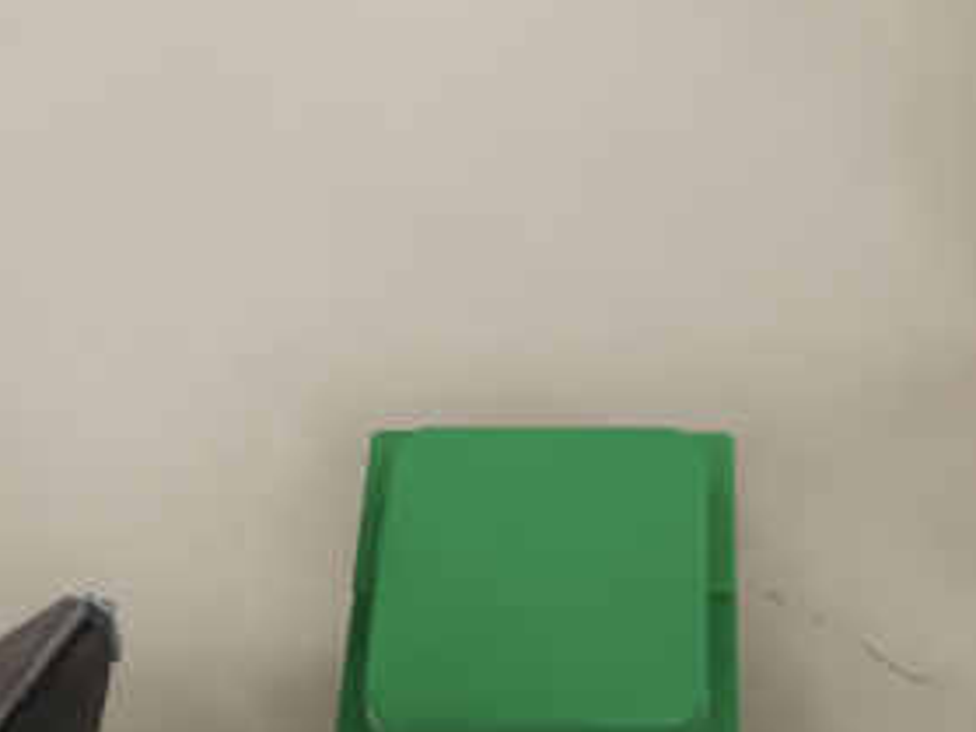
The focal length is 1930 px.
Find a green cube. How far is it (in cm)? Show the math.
Location: (470, 723)
Opposite edges: (342, 672), (738, 672)
Apparent span = 738 - 342 = 396 px
Real span ≈ 3.2 cm
Distance from the camera = focal length · real span / apparent span = 1930 · 3.2 / 396 = 15.6 cm
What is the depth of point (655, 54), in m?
0.253
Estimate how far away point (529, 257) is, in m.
0.231
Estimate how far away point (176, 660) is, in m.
0.197
